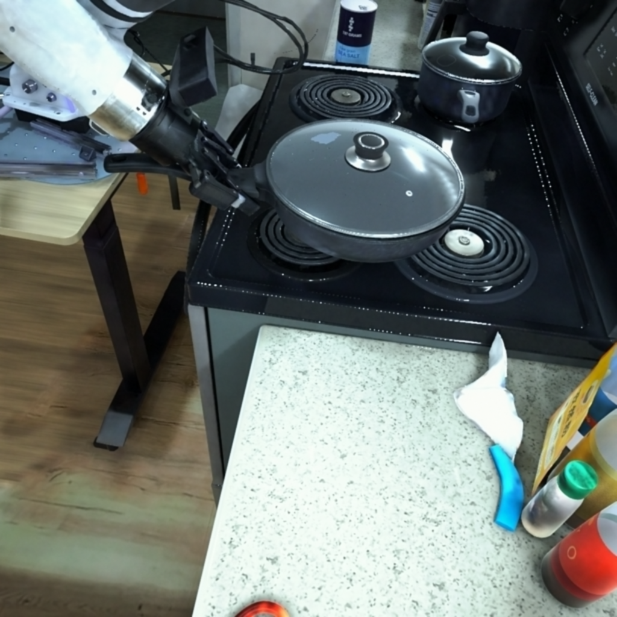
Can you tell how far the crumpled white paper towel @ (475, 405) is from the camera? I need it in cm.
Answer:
Roughly 68.7 centimetres.
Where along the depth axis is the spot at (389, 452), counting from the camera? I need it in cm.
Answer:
Roughly 66.1 centimetres.
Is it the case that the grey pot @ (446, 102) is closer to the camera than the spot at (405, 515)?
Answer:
No.
